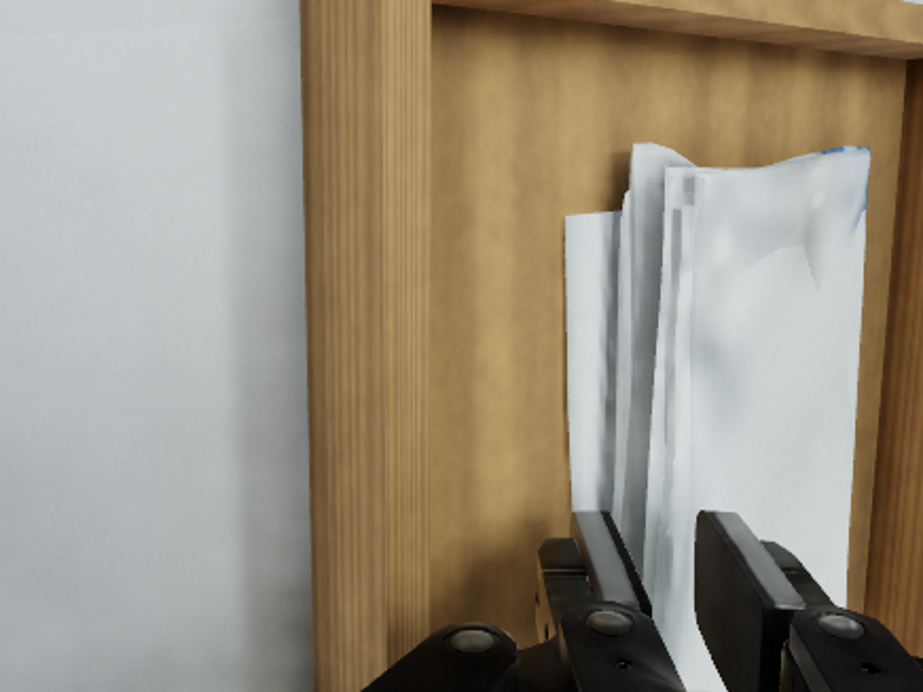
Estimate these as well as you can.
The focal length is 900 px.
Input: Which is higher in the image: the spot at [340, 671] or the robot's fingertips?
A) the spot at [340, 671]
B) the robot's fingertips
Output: B)
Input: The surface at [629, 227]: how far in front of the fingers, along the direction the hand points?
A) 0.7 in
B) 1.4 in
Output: A)
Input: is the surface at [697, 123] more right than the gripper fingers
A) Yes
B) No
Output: A)
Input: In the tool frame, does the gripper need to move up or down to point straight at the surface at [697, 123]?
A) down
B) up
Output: B)
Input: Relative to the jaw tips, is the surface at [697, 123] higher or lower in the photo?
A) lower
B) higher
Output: B)
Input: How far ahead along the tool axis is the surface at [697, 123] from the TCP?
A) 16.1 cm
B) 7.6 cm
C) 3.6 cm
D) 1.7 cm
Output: C)
